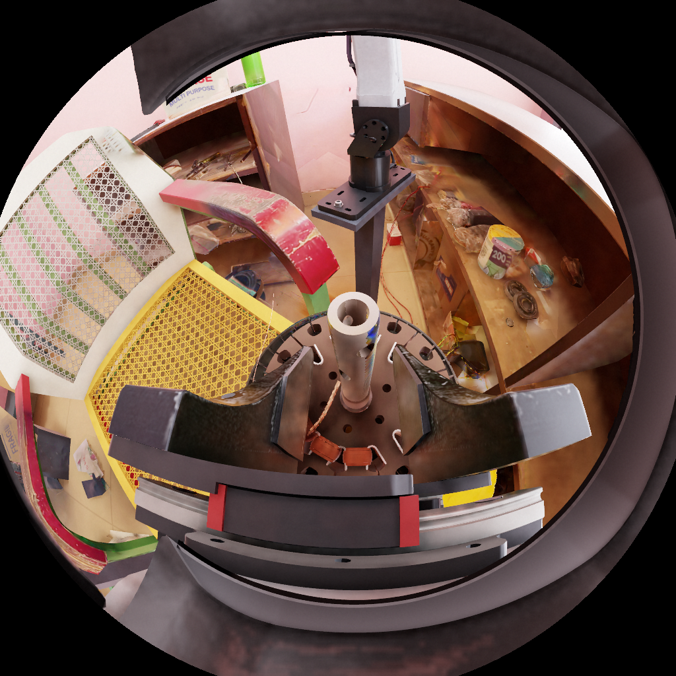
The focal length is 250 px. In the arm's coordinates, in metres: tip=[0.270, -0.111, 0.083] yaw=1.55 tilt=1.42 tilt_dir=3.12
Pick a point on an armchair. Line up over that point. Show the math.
Armchair: pixel (224, 202)
Going straight down, the gripper lands at: (352, 358)
Error right in the image ≈ -0.141 m
Error up in the image ≈ 0.180 m
Image right, in the arm's axes = (cos(yaw), sin(yaw)) = (cos(1.55), sin(1.55)) = (0.021, 1.000)
Image up, in the arm's axes = (-sin(yaw), cos(yaw)) = (-1.000, 0.021)
Move = error right * image right + error up * image up = -0.141 * (0.021, 1.000) + 0.180 * (-1.000, 0.021) = (-0.183, -0.137) m
Goal = tip + move = (0.270, -0.111) + (-0.183, -0.137) = (0.087, -0.248) m
Length of the move = sqrt((-0.183)^2 + (-0.137)^2) = 0.229 m
Lined up before moving (within 0.02 m)? 0.229 >= 0.02, so no
